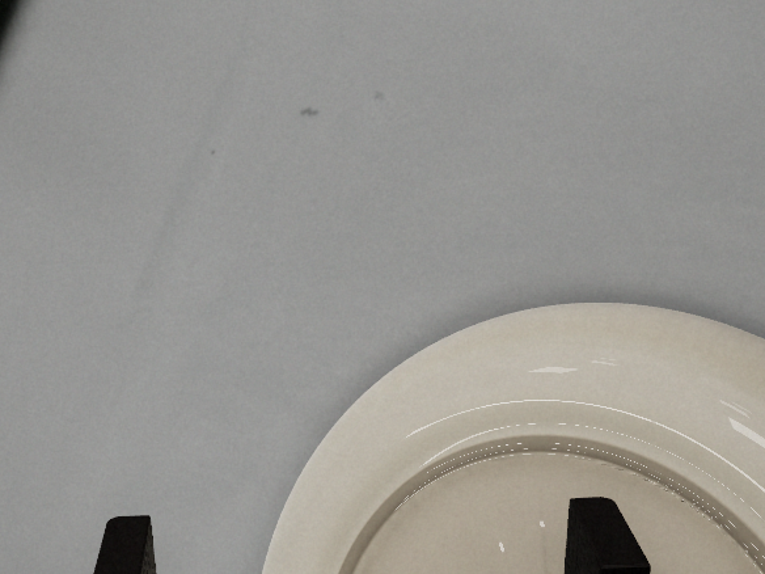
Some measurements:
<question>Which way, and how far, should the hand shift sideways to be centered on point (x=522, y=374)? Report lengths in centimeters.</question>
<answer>4.4 centimetres right</answer>
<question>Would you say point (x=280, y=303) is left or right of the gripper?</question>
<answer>left</answer>
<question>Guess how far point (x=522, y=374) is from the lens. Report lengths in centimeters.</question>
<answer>24.1 centimetres</answer>
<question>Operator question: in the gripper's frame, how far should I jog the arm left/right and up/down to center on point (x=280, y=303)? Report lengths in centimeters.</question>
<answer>1.1 centimetres left; 2.4 centimetres down</answer>
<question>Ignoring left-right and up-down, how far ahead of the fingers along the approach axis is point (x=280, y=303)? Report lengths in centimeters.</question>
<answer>14.1 centimetres</answer>
